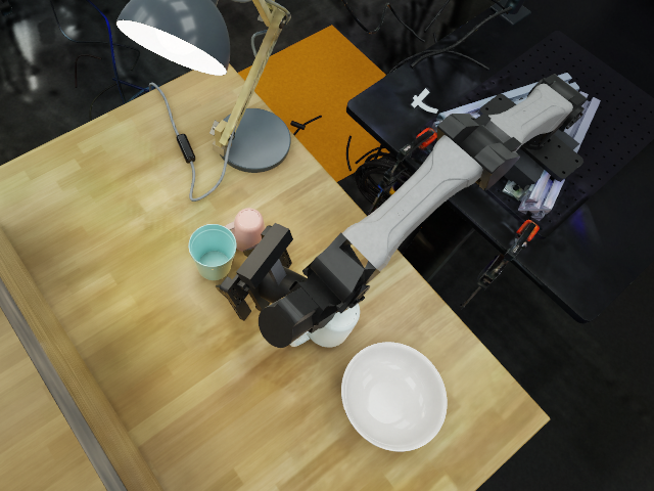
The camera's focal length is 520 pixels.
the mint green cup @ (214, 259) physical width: 7.3 cm
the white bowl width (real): 15.8 cm
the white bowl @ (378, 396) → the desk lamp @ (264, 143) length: 49.7 cm
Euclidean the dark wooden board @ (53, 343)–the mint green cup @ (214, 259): 33.1 cm
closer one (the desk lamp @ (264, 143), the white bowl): the white bowl
